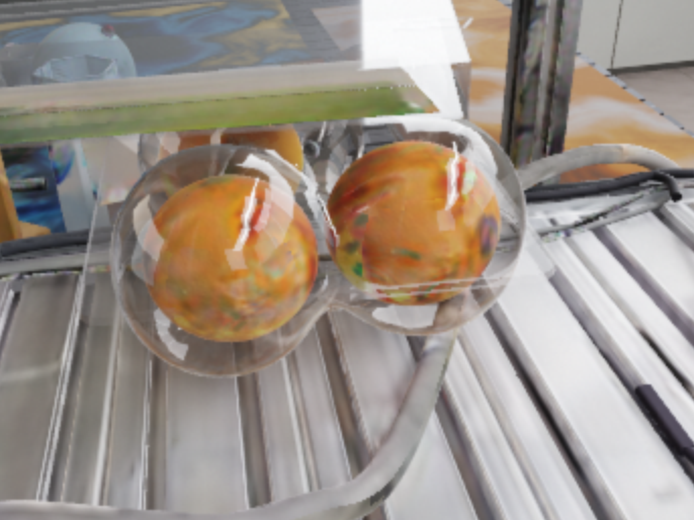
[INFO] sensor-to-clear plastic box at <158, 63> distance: 0.340 m.
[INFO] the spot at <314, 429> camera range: 0.336 m.
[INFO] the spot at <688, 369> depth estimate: 0.368 m.
